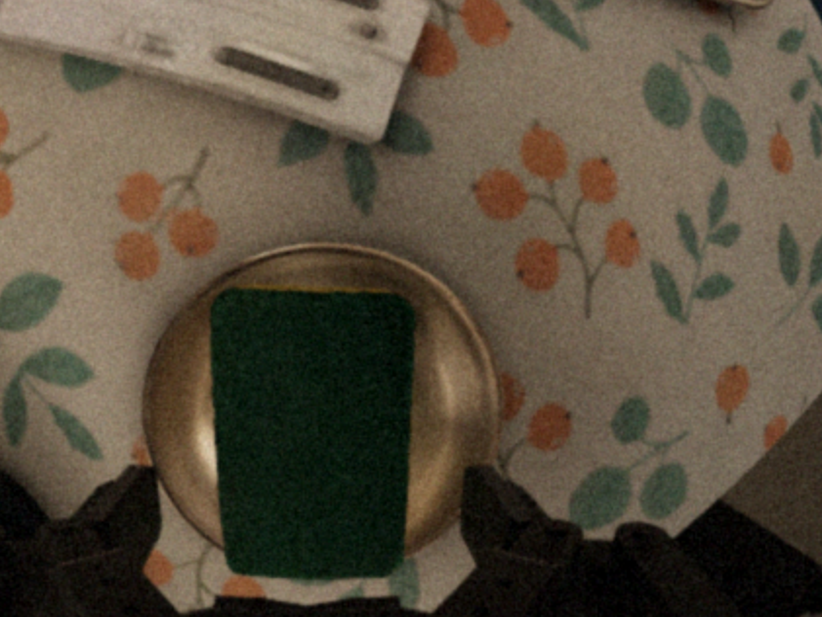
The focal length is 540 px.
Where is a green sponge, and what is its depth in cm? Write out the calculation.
Location: (299, 510)
Edges: (213, 429), (411, 435)
Span in the image = √((411 - 213)² + (435 - 429)²) = 198 px
Real span ≈ 6.7 cm
Depth = focal length × real span / span in the image = 540 × 6.7 / 198 = 18.3 cm
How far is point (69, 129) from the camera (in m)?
0.190
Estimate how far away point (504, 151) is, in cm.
20.0
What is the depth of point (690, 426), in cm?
22.2
